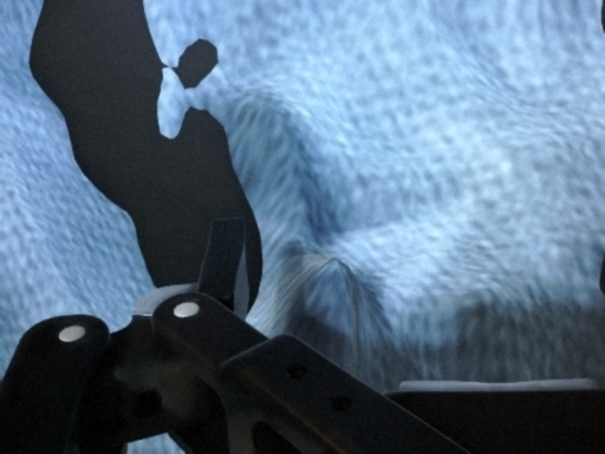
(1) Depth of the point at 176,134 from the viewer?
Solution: 0.207 m.
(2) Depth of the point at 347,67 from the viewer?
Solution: 0.181 m.
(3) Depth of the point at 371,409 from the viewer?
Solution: 0.085 m.
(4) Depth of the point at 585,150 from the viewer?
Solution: 0.164 m.
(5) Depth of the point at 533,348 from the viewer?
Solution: 0.172 m.
